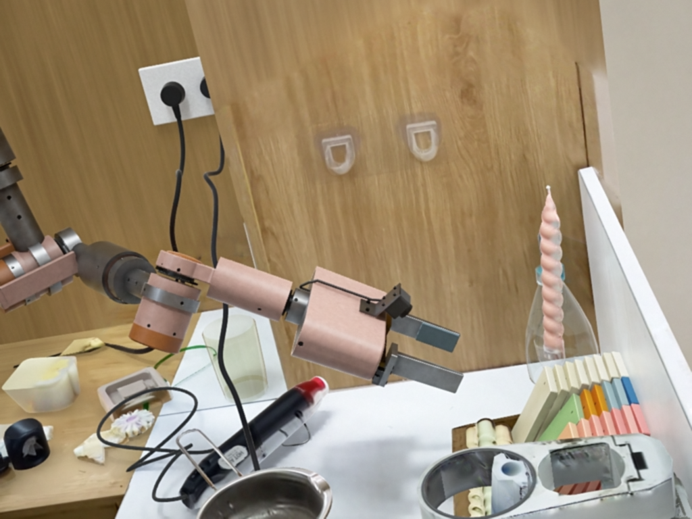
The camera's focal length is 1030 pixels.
Between the cream slab seen at column 536, row 411 and the white tapered block seen at column 44, row 381, the one closer to the camera is the cream slab.
The 3D distance between the white tapered block seen at column 44, row 381 and the spot at pixel column 319, row 329 comes to 23.5 in.
The distance from the metal melting pot seen at column 246, row 490 to the cream slab seen at column 536, row 411 is 12.1 in.
The estimated depth of the spot at pixel column 319, row 329 from the camera is 39.1 in.
Along the camera's viewing axis, the metal melting pot seen at column 246, row 490 is 37.9 in out.
